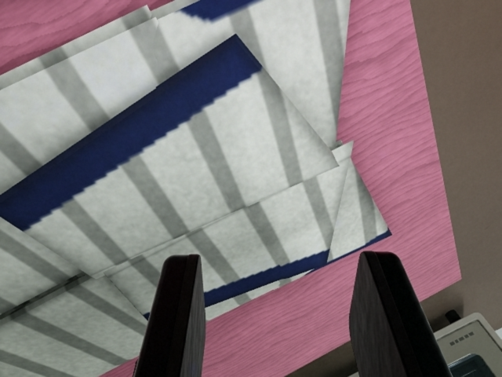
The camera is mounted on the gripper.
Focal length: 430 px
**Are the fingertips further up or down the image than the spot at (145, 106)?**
down

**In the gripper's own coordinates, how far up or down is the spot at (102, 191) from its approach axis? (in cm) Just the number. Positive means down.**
1.7

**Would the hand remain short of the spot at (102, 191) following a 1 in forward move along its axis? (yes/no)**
yes

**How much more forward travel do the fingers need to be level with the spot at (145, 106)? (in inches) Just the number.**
2.5

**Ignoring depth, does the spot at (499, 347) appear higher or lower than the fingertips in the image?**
lower

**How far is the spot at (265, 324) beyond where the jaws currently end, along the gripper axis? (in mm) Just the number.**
129

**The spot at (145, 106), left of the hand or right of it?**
left

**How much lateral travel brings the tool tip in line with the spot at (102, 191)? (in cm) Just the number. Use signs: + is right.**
-5.6

